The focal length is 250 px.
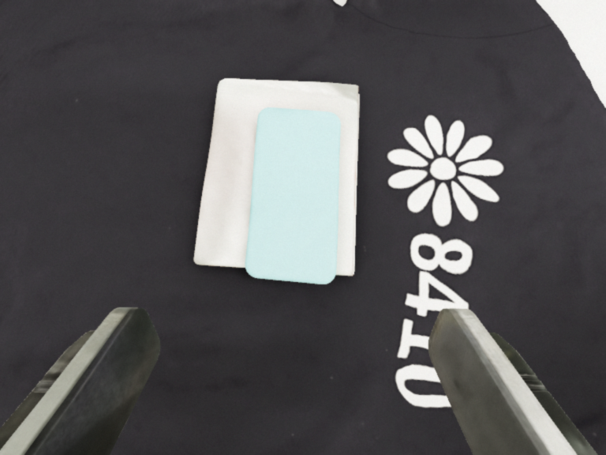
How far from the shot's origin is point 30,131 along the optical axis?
25.3 cm

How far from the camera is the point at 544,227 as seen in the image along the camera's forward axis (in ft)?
0.771

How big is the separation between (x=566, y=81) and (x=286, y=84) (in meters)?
0.288

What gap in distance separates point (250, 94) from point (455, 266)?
0.786 feet

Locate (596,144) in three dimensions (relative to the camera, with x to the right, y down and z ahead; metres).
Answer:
(0.287, -0.081, 0.249)

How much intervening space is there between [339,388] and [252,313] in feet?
0.313

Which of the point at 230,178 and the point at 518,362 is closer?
the point at 518,362

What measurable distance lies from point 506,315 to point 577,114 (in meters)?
0.215

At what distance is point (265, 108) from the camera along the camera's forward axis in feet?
0.702

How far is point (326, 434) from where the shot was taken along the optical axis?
0.672ft

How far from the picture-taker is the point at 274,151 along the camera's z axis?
20.7 centimetres

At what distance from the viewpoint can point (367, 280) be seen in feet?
0.747

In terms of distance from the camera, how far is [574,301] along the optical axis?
0.223m

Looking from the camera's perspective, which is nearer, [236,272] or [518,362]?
[518,362]

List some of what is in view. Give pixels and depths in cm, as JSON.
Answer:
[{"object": "light blue rounded slab", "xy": [301, 156], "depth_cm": 20.7}]

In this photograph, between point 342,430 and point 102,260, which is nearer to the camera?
point 342,430

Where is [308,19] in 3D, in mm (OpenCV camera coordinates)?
(5, -216, 265)

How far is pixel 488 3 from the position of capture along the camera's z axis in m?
0.277
